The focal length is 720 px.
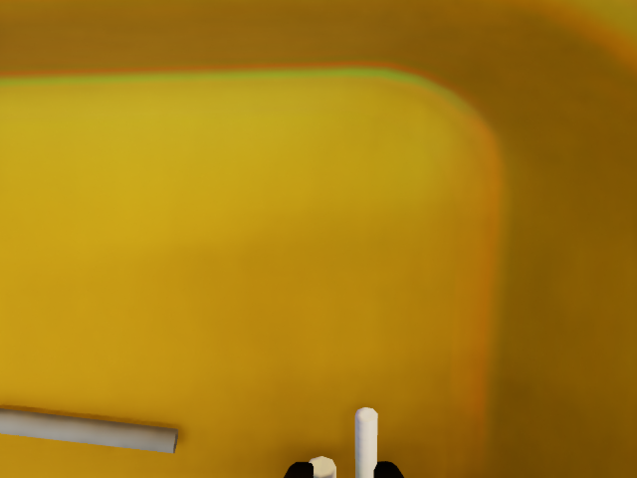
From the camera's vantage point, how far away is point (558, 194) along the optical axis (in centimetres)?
7.2

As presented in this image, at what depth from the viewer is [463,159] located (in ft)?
0.268

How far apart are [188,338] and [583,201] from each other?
0.052 metres

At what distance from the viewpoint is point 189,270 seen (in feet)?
0.295

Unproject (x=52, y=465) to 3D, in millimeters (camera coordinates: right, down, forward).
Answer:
(-39, 33, 105)

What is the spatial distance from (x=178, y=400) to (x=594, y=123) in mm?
66

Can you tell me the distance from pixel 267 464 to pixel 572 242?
55 mm

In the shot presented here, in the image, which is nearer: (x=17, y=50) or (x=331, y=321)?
(x=17, y=50)

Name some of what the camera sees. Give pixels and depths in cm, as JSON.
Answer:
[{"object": "grey tube", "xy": [135, 435], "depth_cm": 9.9}, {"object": "white cylinder", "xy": [365, 431], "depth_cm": 9.6}]

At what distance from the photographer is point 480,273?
3.47 inches

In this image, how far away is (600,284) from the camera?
7.0 centimetres

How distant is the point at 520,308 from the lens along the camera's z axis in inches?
3.31

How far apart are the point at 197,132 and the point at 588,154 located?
42 mm

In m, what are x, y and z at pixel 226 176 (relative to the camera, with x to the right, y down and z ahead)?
(-0.011, -0.007, 0.084)

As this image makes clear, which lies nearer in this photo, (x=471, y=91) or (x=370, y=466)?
(x=471, y=91)

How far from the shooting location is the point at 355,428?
98 millimetres

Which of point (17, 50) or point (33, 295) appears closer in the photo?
point (17, 50)

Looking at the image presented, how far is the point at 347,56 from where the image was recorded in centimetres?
7.0
